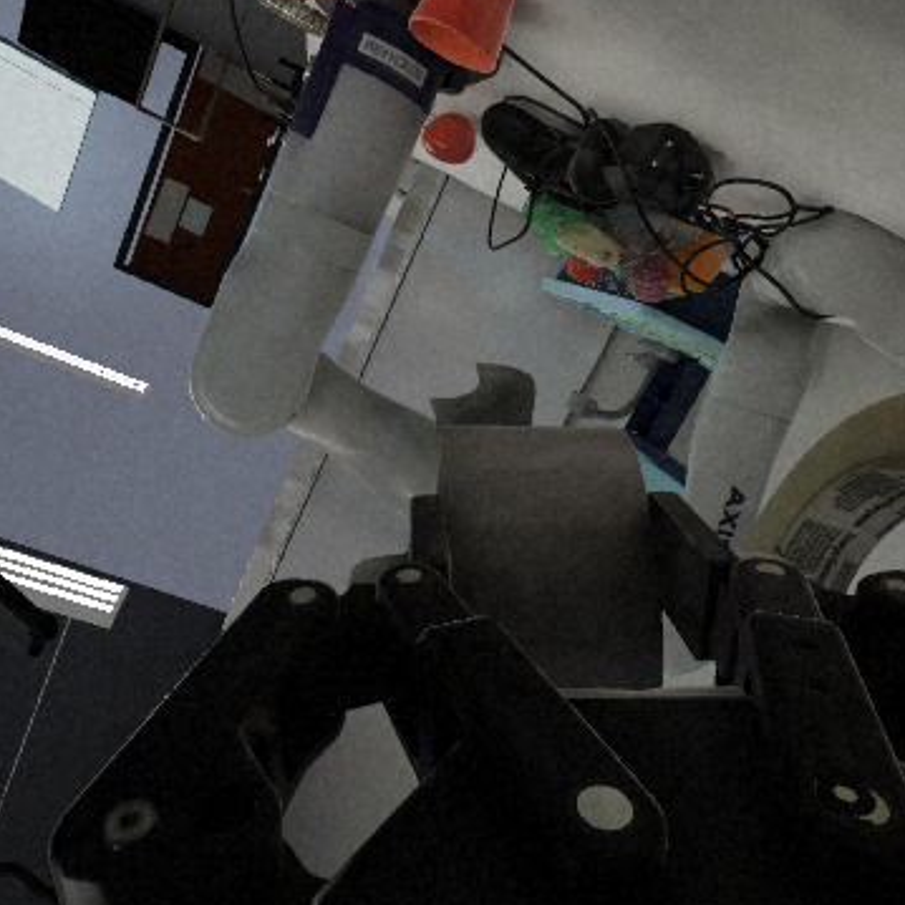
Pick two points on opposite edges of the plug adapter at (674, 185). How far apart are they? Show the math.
True span ≈ 7.5 cm
Opposite edges: (652, 123), (688, 221)
Span in the image = √((688 − 652)² + (221 − 123)²) = 104 px
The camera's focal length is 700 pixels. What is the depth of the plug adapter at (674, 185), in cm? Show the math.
Distance = focal length × true span / span in the image = 700 × 7.5 / 104 = 50.5 cm
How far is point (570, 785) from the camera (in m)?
0.071
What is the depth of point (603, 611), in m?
0.151
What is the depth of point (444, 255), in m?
1.357
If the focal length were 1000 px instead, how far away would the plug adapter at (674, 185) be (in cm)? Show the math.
Distance = focal length × true span / span in the image = 1000 × 7.5 / 104 = 72.1 cm
